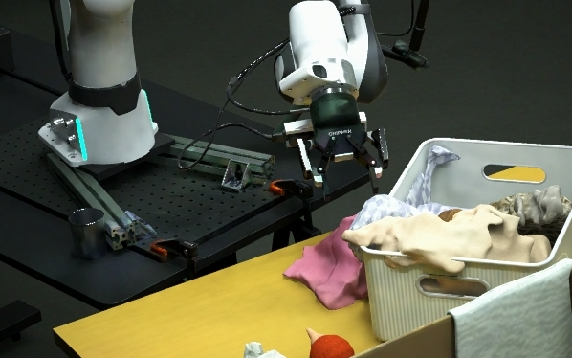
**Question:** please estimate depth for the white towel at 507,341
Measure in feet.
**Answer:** Judging by eye, the white towel at 507,341 is 10.0 feet from the camera.

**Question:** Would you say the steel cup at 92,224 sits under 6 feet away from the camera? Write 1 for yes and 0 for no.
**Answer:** 0

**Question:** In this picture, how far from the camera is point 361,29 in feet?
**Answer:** In camera coordinates, point 361,29 has a depth of 12.3 feet.

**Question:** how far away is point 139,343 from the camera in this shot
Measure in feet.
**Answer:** Point 139,343 lies at roughly 11.5 feet from the camera.

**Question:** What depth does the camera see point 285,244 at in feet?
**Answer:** From the lens, point 285,244 is about 13.0 feet away.

